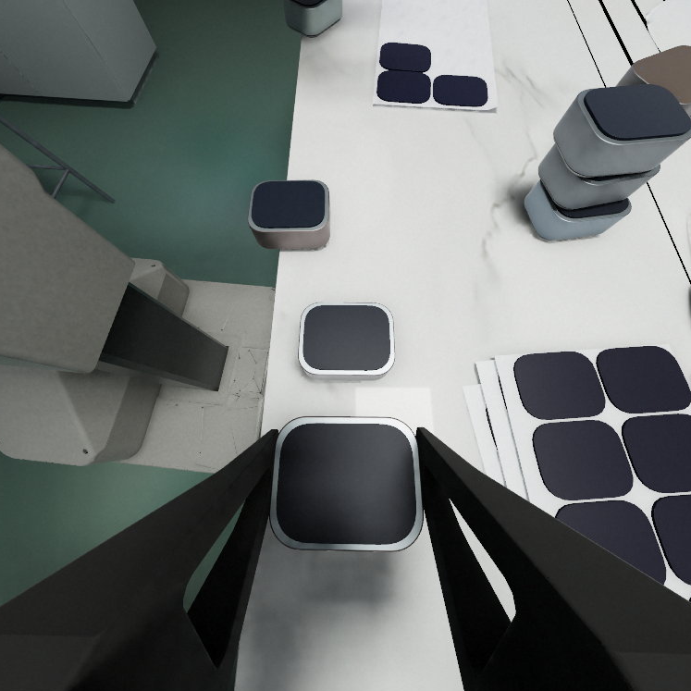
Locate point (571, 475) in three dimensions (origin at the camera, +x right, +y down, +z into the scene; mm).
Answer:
(127, 74, 145)

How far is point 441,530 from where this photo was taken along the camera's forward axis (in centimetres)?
8.2

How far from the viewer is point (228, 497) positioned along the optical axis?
0.07m

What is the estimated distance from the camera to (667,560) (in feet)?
0.44

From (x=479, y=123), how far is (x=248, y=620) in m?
0.40

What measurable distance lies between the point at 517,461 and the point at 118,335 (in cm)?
48.2

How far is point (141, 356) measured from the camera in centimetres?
40.7

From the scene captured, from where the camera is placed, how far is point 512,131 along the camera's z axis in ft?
0.78

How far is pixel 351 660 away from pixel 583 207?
1.006ft

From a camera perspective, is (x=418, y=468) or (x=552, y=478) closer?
(x=418, y=468)

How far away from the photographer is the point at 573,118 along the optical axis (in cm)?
15.4

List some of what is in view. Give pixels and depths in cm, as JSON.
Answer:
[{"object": "white backing sheet", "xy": [414, 14], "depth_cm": 28.7}]

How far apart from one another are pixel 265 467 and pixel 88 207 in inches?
65.83

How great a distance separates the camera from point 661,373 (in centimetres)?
16.3

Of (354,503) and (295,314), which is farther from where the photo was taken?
(295,314)

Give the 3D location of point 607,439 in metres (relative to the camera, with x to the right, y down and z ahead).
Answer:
(0.153, 0.056, 0.151)

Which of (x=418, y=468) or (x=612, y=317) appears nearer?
(x=418, y=468)

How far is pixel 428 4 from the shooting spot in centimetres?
29.4
